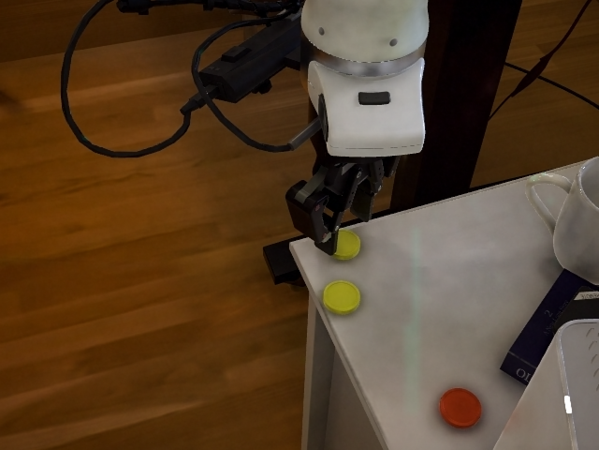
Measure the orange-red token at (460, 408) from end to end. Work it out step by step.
Real size ≈ 3.3 cm
Endpoints: (444, 392), (475, 423)
Size in the image = √((475 − 444)² + (423 − 392)²) = 44 px
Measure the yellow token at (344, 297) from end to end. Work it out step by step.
Real size ≈ 3.3 cm
Endpoints: (323, 297), (360, 297)
Size in the image = 360 − 323 = 37 px
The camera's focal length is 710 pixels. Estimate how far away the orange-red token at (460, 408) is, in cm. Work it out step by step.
Depth = focal length × real size / size in the image = 710 × 3.3 / 44 = 53.2 cm
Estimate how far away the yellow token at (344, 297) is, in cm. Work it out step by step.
Depth = focal length × real size / size in the image = 710 × 3.3 / 37 = 63.3 cm
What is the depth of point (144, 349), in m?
1.302
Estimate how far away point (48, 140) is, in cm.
165.2
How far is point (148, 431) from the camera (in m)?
1.200
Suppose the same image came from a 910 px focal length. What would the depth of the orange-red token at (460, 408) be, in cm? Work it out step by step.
Depth = focal length × real size / size in the image = 910 × 3.3 / 44 = 68.2 cm
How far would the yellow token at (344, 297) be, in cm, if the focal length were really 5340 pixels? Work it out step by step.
Depth = focal length × real size / size in the image = 5340 × 3.3 / 37 = 476.3 cm
